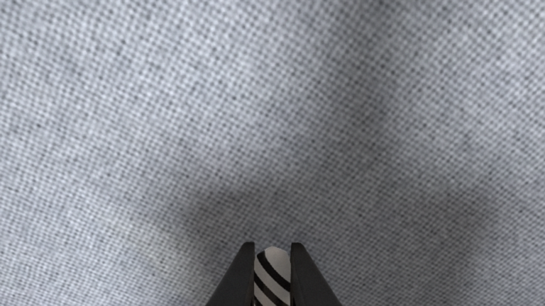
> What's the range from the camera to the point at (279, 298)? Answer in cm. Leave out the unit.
10.7
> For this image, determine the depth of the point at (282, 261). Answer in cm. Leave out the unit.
10.4
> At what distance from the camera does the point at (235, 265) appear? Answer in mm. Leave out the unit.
89
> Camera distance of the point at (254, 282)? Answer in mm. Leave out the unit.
106
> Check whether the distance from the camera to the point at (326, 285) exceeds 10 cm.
no
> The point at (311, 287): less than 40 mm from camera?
no
